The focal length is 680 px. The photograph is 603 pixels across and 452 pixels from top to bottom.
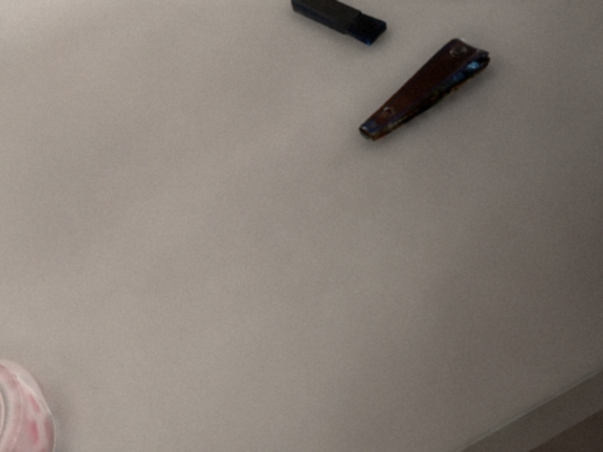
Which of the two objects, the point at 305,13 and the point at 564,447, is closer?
the point at 305,13

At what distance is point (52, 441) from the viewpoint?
0.179m

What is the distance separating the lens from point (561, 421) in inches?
6.83

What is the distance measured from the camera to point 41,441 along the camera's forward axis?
173 mm

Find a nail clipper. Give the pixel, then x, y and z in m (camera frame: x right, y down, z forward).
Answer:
(409, 100), at (0.036, -0.041, 0.226)

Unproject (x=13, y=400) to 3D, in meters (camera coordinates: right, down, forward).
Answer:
(-0.073, 0.044, 0.171)

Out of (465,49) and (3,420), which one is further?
(465,49)

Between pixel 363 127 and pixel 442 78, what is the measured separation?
1.19 inches

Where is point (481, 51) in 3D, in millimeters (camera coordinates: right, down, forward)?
(59, -58, 228)

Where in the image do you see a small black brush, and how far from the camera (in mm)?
[360,28], 263 mm

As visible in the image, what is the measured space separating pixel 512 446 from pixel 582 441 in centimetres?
91.2

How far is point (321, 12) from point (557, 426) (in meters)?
0.179

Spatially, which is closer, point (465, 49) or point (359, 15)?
point (465, 49)

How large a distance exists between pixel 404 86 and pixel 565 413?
11.5cm

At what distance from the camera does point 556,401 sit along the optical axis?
163mm

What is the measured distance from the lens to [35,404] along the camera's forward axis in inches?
6.96

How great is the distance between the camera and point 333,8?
10.80 inches

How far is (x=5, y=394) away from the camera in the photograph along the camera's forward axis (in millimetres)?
172

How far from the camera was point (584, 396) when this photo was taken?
0.169 m
